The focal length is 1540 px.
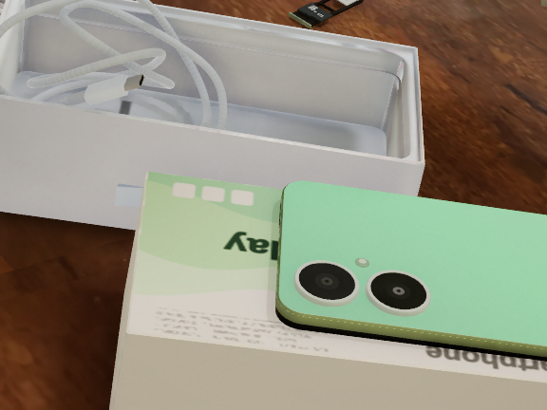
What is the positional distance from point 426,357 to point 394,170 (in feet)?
0.377

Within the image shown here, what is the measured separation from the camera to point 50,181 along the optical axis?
63.1 cm

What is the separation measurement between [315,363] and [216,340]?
0.035 meters

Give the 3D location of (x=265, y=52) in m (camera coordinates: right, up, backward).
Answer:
(-0.004, 0.068, -0.687)

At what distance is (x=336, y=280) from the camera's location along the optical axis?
53.7cm

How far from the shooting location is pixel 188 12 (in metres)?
0.683

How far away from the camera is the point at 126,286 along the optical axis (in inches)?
23.40

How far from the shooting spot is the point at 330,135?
695mm

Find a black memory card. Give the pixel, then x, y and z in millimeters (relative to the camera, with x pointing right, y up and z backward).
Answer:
[310, 9], at (19, 101, -794)

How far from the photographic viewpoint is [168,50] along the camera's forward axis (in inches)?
27.16

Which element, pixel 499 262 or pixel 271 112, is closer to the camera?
pixel 499 262

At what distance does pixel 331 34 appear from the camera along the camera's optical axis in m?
0.685

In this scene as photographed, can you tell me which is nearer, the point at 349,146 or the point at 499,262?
the point at 499,262

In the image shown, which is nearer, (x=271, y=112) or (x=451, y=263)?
(x=451, y=263)

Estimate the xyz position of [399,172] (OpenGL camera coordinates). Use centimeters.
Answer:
(5.1, 1.3, -61.9)

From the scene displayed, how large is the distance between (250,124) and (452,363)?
0.204m

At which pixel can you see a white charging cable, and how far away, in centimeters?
(101, 83), 61.5 centimeters

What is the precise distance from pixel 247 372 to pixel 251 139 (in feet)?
0.403

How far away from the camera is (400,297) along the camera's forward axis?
0.534m
